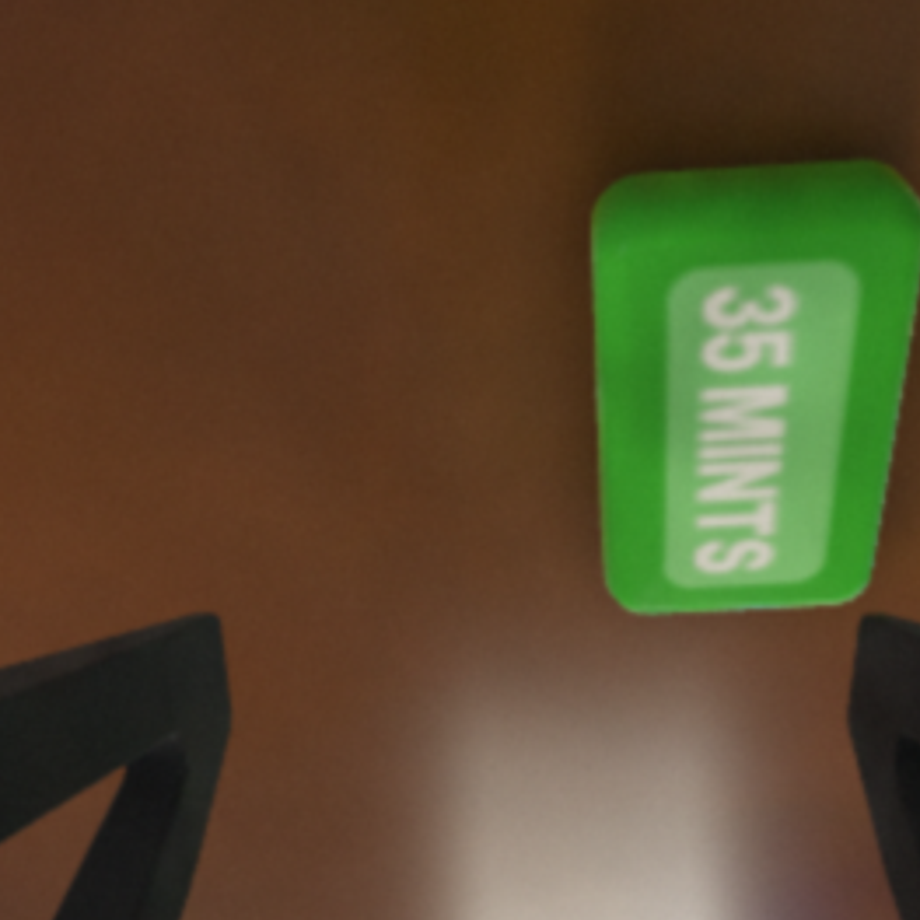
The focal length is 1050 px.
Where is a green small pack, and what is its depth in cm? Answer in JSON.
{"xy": [802, 320], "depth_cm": 15.8}
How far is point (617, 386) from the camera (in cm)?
16.5
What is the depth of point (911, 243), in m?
0.151
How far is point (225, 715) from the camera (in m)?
0.116
